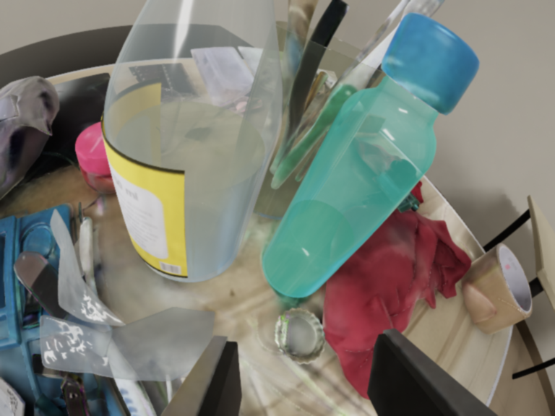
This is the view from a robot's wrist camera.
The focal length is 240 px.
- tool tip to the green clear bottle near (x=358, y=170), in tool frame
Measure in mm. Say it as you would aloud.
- Right: seventeen millimetres, up: sixty millimetres, forward: thirteen millimetres.
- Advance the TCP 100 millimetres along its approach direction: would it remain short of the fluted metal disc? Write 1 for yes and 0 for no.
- 0
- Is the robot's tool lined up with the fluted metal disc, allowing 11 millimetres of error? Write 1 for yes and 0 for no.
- 0
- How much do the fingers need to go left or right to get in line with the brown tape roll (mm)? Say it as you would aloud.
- Right: one hundred ninety-two millimetres.
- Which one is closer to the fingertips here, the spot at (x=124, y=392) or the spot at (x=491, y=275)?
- The spot at (x=124, y=392).
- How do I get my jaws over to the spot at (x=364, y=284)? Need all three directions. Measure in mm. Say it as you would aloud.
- Right: forty millimetres, up: six millimetres, forward: sixty-five millimetres.
